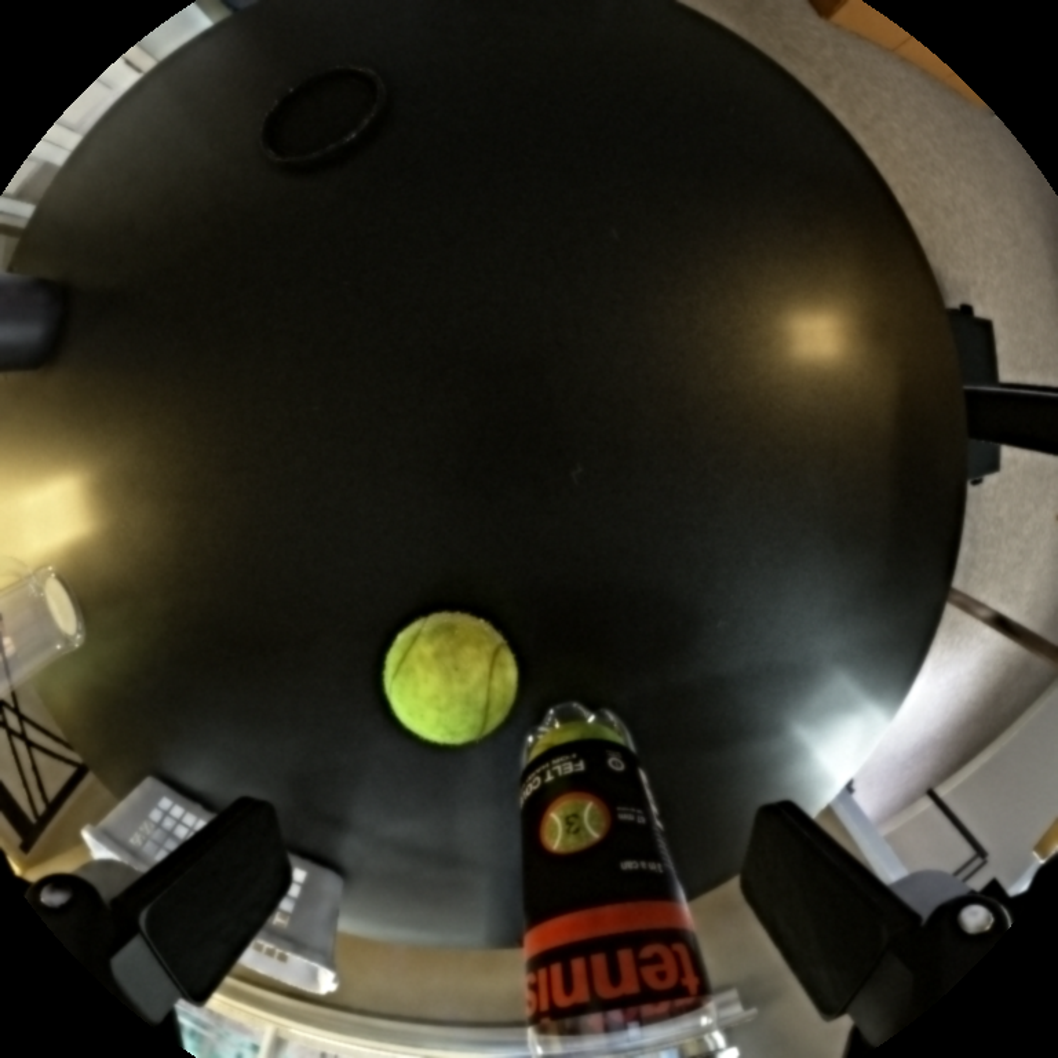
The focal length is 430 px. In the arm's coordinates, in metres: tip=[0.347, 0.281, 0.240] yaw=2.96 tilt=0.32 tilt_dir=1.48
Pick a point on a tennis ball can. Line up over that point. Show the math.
Tennis ball can: pixel (588, 977)
Going straight down, the gripper lands at: (513, 556)
Error right in the image ~ 0.023 m
Error up in the image ~ -0.093 m
Image right, in the arm's axes = (cos(yaw), sin(yaw)) = (cos(2.96), sin(2.96)) = (-0.984, 0.181)
Image up, in the arm's axes = (-sin(yaw), cos(yaw)) = (-0.181, -0.984)
Move = error right * image right + error up * image up = 0.023 * (-0.984, 0.181) + (-0.093) * (-0.181, -0.984) = (-0.006, 0.096) m
Target = tip + move = (0.347, 0.281) + (-0.006, 0.096) = (0.341, 0.377) m
Distance to move = sqrt((-0.006)**2 + 0.096**2) = 0.096 m
Already lined up (within 0.02 m)? 0.096 >= 0.02, so no
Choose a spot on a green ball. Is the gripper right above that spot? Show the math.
Green ball: pixel (464, 701)
Going straight down, the gripper lands at: (513, 556)
Error right in the image ~ -0.022 m
Error up in the image ~ -0.047 m
Image right, in the arm's axes = (cos(yaw), sin(yaw)) = (cos(2.96), sin(2.96)) = (-0.984, 0.181)
Image up, in the arm's axes = (-sin(yaw), cos(yaw)) = (-0.181, -0.984)
Move = error right * image right + error up * image up = -0.022 * (-0.984, 0.181) + (-0.047) * (-0.181, -0.984) = (0.030, 0.042) m
Target = tip + move = (0.347, 0.281) + (0.030, 0.042) = (0.377, 0.323) m
Distance to move = sqrt(0.030**2 + 0.042**2) = 0.052 m
Lined up (within 0.02 m)? 0.052 >= 0.02, so no
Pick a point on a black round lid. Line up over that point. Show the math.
Black round lid: pixel (343, 110)
Going straight down, the gripper lands at: (513, 556)
Error right in the image ~ -0.102 m
Error up in the image ~ 0.274 m
Image right, in the arm's axes = (cos(yaw), sin(yaw)) = (cos(2.96), sin(2.96)) = (-0.984, 0.181)
Image up, in the arm's axes = (-sin(yaw), cos(yaw)) = (-0.181, -0.984)
Move = error right * image right + error up * image up = -0.102 * (-0.984, 0.181) + 0.274 * (-0.181, -0.984) = (0.051, -0.288) m
Target = tip + move = (0.347, 0.281) + (0.051, -0.288) = (0.398, -0.007) m
Distance to move = sqrt(0.051**2 + (-0.288)**2) = 0.292 m
Already lined up (within 0.02 m)? 0.292 >= 0.02, so no
